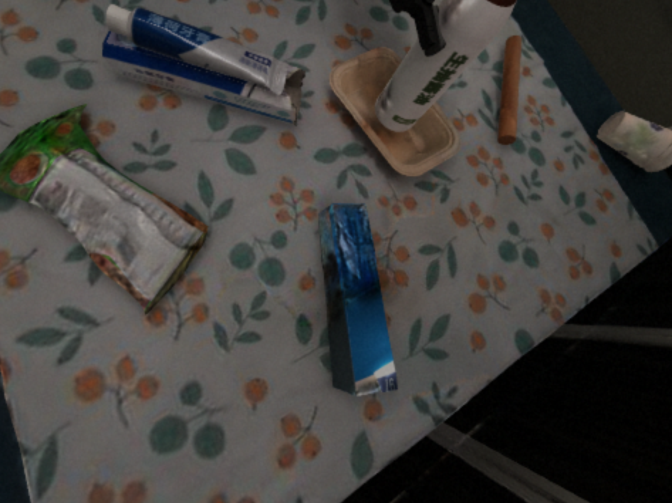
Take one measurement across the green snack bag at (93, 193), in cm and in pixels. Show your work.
Actual span ≈ 21.8 cm
Edge pixels: (15, 136), (190, 263)
Span in pixels = √((190 - 15)² + (263 - 136)²) = 216 px
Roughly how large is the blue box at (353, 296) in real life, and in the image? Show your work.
Actual span ≈ 20.2 cm
Edge pixels: (342, 203), (366, 394)
Span in pixels = √((366 - 342)² + (394 - 203)²) = 193 px
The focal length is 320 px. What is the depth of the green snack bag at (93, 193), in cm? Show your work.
Distance = focal length · actual span / span in pixels = 320 · 21.8 / 216 = 32.3 cm
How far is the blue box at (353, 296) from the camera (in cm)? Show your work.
Distance = focal length · actual span / span in pixels = 320 · 20.2 / 193 = 33.5 cm
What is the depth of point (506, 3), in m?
0.263
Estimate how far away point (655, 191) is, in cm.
58.2
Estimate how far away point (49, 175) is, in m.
0.320
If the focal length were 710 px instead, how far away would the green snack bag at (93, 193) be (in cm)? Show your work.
Distance = focal length · actual span / span in pixels = 710 · 21.8 / 216 = 71.7 cm
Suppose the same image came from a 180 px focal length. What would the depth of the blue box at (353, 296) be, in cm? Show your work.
Distance = focal length · actual span / span in pixels = 180 · 20.2 / 193 = 18.8 cm
